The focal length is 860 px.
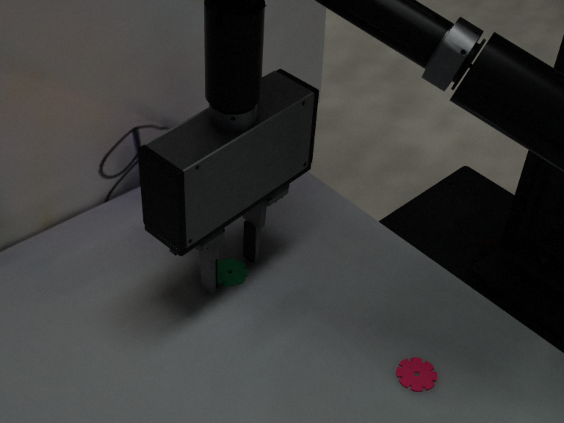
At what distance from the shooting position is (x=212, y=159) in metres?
0.625

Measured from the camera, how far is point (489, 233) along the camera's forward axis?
1365mm

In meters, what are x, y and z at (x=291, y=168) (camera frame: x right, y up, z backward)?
(0.008, 0.036, -0.719)

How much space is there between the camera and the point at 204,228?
66.3cm

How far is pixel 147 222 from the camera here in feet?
2.197

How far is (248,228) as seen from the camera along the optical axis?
75.9 centimetres

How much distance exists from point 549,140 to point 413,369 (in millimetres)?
242

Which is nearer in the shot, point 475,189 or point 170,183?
point 170,183

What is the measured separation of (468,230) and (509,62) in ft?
2.762

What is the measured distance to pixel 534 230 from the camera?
1.257 meters

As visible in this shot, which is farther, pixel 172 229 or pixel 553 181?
pixel 553 181

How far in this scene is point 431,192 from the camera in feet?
4.695

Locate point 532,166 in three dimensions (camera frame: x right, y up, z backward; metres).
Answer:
(0.337, 0.061, -1.160)

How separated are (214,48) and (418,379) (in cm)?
31.2

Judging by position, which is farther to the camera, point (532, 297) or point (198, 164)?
point (532, 297)

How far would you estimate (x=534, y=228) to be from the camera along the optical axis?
1255 millimetres

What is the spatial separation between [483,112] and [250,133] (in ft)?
0.578
